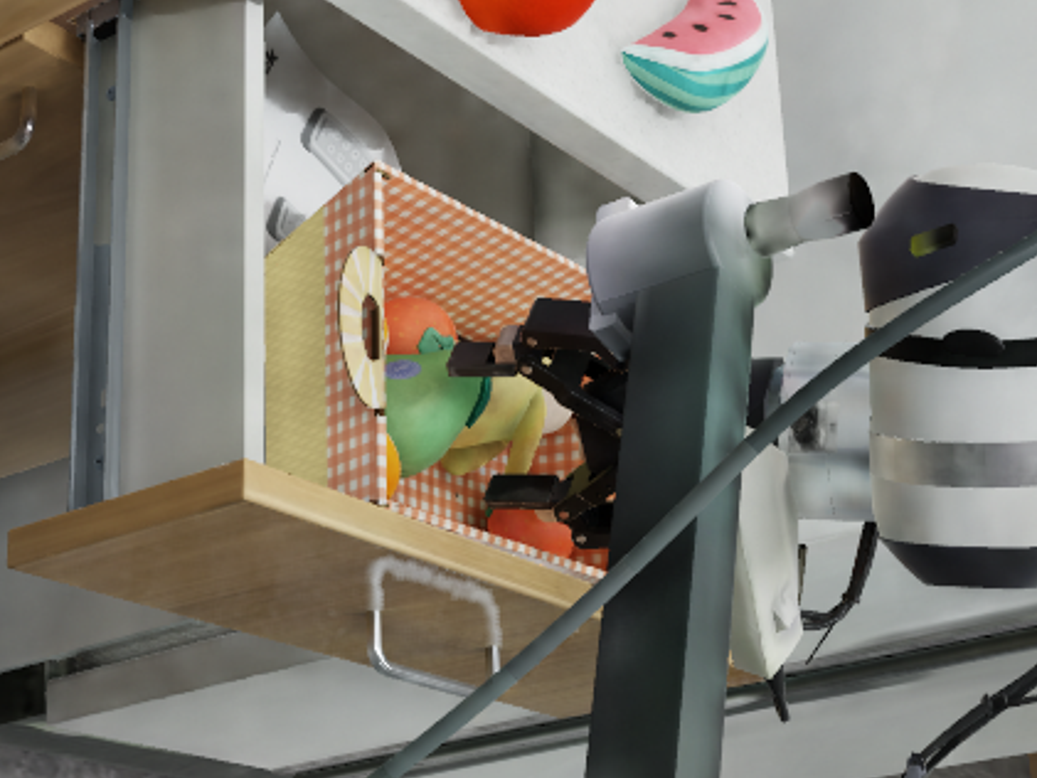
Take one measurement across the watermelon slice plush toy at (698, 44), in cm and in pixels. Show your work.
Real span ~ 5.7 cm
Endpoints: (674, 17), (739, 90)
Span in the image = sqrt((739 - 674)**2 + (90 - 17)**2) = 98 px
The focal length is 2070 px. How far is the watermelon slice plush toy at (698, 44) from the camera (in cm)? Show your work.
Depth = focal length * real span / span in the image = 2070 * 5.7 / 98 = 120.4 cm
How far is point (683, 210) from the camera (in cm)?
48.8
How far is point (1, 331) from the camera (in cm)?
141.5
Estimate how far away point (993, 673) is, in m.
1.651
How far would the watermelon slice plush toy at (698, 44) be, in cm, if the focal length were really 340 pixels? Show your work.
Depth = focal length * real span / span in the image = 340 * 5.7 / 98 = 19.8 cm
